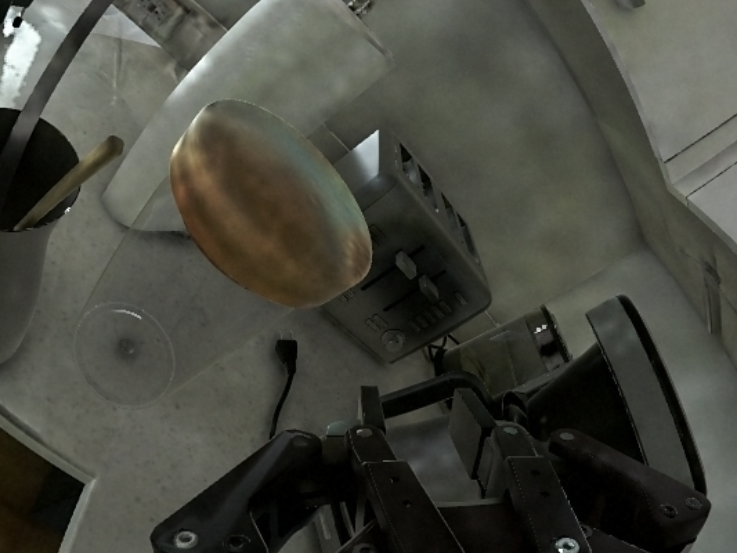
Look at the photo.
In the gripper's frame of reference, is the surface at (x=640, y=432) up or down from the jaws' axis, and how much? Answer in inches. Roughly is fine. down by 2 inches
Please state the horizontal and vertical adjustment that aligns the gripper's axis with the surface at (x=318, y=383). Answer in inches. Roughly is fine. left by 2 inches and down by 4 inches
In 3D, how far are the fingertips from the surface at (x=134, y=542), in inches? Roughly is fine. about 9 inches
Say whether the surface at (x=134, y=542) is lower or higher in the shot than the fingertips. lower
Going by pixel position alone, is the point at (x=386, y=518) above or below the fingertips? below
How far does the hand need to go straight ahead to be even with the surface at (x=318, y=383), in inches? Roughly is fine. about 12 inches
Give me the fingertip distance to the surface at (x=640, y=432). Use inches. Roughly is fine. about 7 inches
